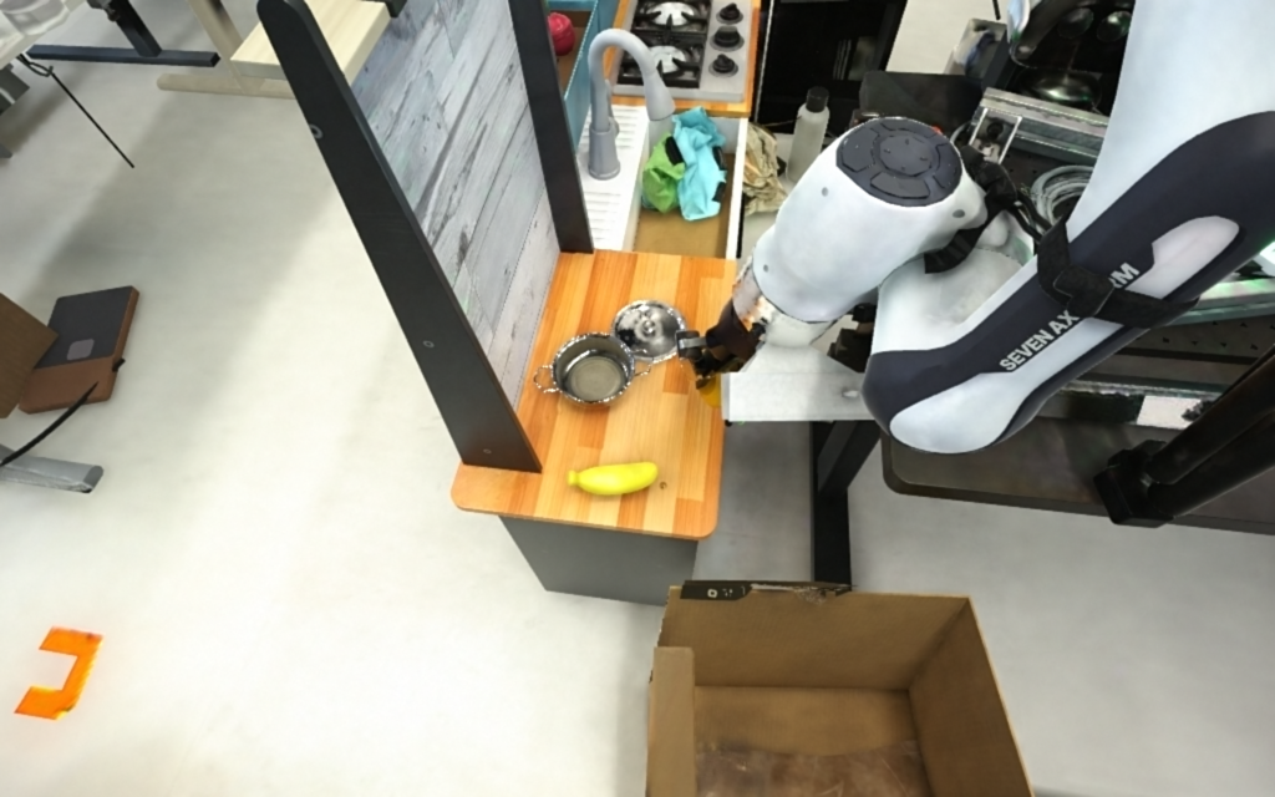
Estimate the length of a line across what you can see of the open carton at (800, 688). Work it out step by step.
Physical size ≈ 44.0 cm
Opposite edges: (649, 688), (999, 688)
Apparent size = 999 − 649 = 350 px
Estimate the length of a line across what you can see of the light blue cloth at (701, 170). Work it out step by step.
Physical size ≈ 18.9 cm
Opposite edges: (697, 107), (705, 219)
Apparent size = √((705 − 697)² + (219 − 107)²) = 112 px
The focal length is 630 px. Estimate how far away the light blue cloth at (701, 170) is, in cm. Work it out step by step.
Distance from the camera = focal length × physical size / apparent size = 630 × 18.9 / 112 = 106.3 cm
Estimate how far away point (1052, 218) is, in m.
0.656
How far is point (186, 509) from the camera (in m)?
1.321
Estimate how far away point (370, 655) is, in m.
1.160
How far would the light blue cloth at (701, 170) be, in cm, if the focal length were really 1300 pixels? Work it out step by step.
Distance from the camera = focal length × physical size / apparent size = 1300 × 18.9 / 112 = 219.4 cm
